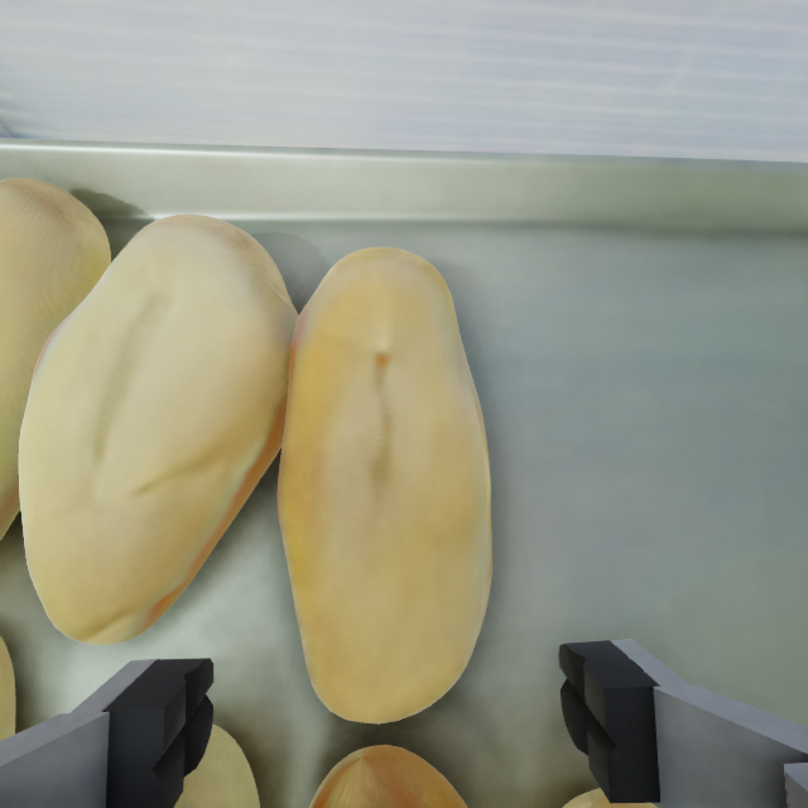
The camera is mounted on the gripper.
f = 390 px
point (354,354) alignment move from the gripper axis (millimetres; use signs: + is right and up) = (-11, 75)
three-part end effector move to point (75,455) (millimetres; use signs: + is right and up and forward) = (-82, 46, 19)
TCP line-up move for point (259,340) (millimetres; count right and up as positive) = (-41, 80)
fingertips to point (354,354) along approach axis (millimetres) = 27
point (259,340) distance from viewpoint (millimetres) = 121
